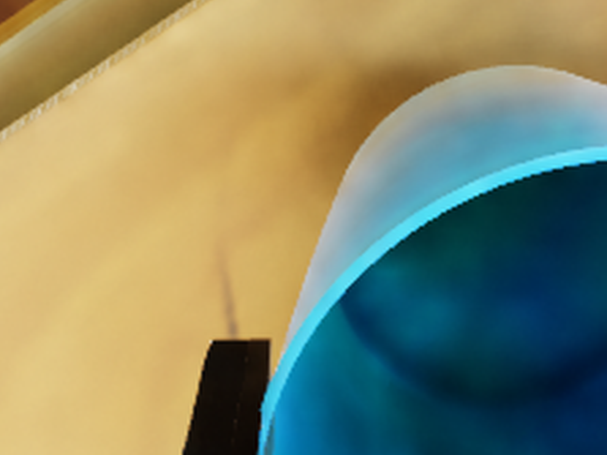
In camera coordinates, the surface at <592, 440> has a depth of 8.5 inches.
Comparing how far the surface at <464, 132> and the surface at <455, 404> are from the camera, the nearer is the surface at <464, 132>.
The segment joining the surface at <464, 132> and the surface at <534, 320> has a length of 3.0 inches.
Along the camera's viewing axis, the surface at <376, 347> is 8.9 inches out.
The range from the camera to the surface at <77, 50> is 10.7 inches.
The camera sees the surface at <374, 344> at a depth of 8.9 inches.
